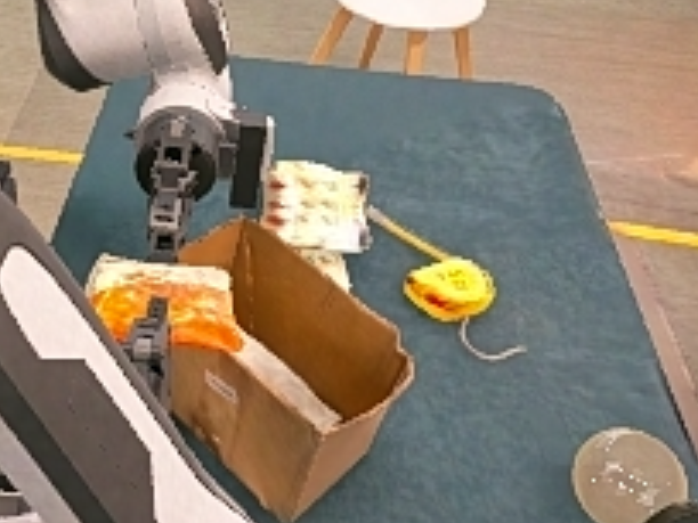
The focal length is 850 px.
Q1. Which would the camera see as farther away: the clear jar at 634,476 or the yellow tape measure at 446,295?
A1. yellow tape measure

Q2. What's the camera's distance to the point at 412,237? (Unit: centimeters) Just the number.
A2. 111

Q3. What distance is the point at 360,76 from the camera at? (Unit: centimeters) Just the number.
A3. 139

